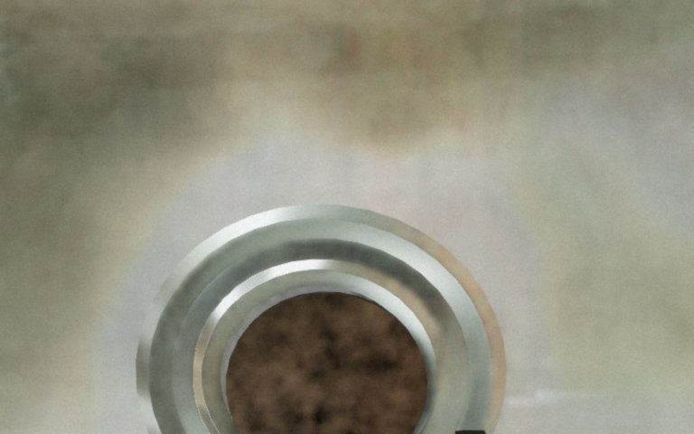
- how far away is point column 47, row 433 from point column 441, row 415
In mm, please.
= 120
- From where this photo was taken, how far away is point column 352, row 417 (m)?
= 0.194
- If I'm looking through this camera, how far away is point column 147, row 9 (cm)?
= 17.9
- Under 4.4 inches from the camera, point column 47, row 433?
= no
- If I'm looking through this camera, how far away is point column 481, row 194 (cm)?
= 19.0
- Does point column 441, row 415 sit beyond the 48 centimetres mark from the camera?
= no
